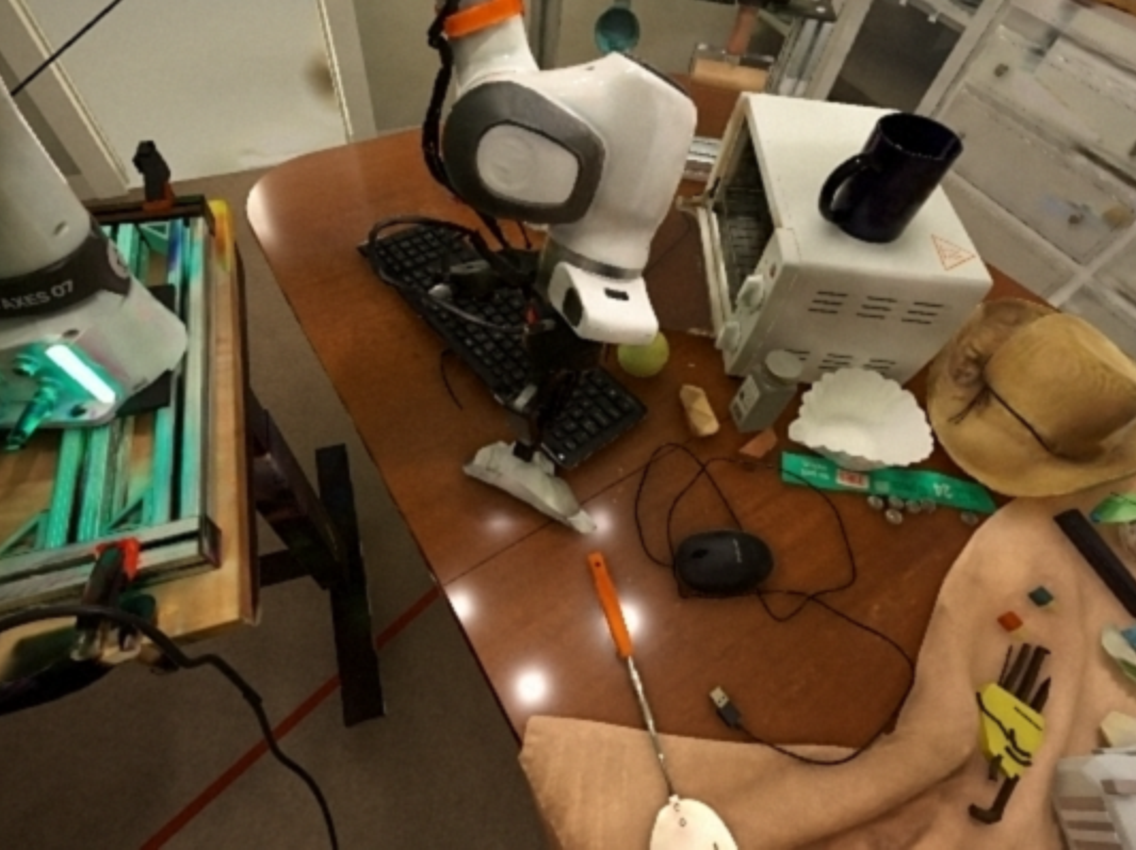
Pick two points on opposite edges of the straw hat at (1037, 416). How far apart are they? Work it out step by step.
Real span ≈ 23.6 cm
Edge pixels: (981, 483), (1105, 337)
Span in pixels = √((1105 - 981)² + (483 - 337)²) = 192 px
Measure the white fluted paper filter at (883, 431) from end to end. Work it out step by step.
Real span ≈ 15.3 cm
Edge pixels: (805, 392), (928, 454)
Span in pixels = √((928 - 805)² + (454 - 392)²) = 138 px
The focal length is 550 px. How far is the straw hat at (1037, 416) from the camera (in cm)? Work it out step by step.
Distance from the camera = focal length · real span / span in pixels = 550 · 23.6 / 192 = 67.6 cm
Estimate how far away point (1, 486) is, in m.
0.515
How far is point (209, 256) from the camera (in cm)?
68.9
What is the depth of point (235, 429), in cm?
57.5
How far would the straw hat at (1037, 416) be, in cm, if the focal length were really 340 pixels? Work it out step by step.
Distance from the camera = focal length · real span / span in pixels = 340 · 23.6 / 192 = 41.8 cm
